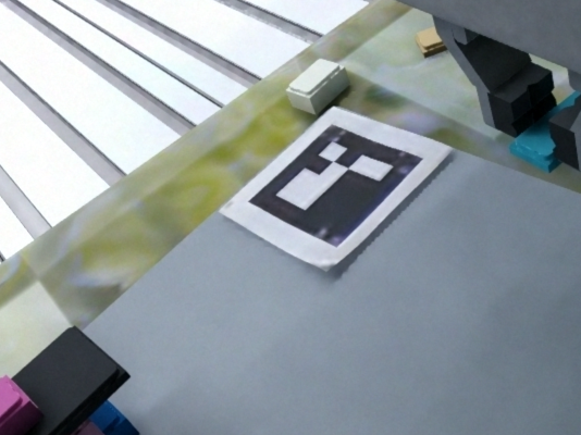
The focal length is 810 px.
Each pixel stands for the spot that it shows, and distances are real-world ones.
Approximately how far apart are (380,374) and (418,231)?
5.9 cm

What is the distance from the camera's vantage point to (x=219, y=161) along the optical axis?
0.355 metres

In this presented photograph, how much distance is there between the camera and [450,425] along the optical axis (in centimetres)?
22.8

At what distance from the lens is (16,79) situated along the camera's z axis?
0.502 m

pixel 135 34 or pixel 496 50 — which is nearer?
pixel 496 50

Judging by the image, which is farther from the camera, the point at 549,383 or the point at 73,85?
the point at 73,85

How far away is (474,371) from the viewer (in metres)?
0.238

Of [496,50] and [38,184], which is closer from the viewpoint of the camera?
[496,50]

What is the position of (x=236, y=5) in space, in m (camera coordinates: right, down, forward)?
(-0.032, -0.125, 0.475)

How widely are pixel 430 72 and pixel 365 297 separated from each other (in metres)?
0.125

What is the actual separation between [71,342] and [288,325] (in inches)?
2.75

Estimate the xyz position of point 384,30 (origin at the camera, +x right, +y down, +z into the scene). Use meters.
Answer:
(0.045, -0.090, 0.385)

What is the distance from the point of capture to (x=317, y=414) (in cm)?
24.6

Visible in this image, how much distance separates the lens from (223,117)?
0.378 meters

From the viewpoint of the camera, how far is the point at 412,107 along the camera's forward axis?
1.103 ft

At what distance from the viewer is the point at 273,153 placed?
1.134ft

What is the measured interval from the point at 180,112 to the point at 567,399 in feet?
0.789
